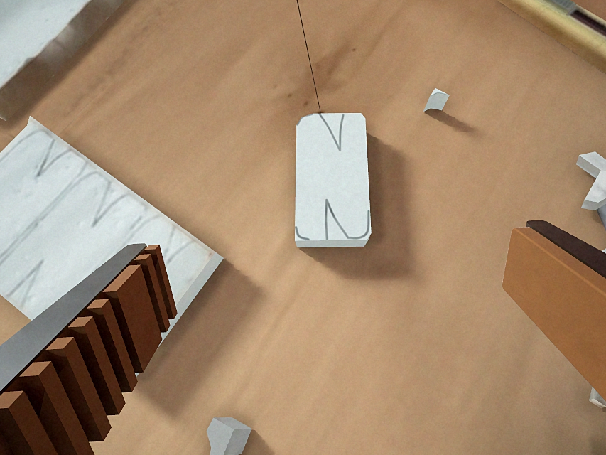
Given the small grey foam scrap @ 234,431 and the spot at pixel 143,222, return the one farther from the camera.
the spot at pixel 143,222
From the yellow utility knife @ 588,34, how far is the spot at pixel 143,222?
24.2 cm
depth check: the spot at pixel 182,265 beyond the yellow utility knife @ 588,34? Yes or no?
no
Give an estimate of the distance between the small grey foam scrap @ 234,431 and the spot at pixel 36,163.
14.8 cm
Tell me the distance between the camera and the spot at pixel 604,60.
17.3 cm
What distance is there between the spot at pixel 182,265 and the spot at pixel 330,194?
7.0 cm
